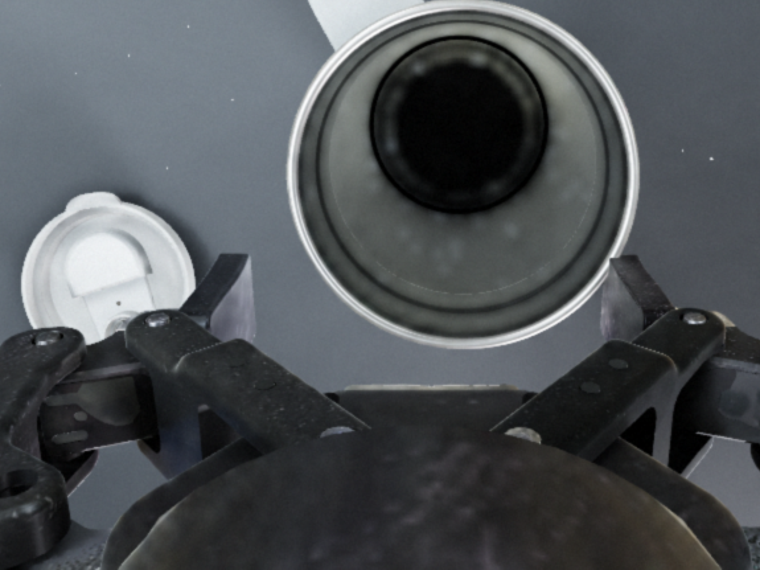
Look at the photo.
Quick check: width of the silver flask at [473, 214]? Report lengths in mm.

83

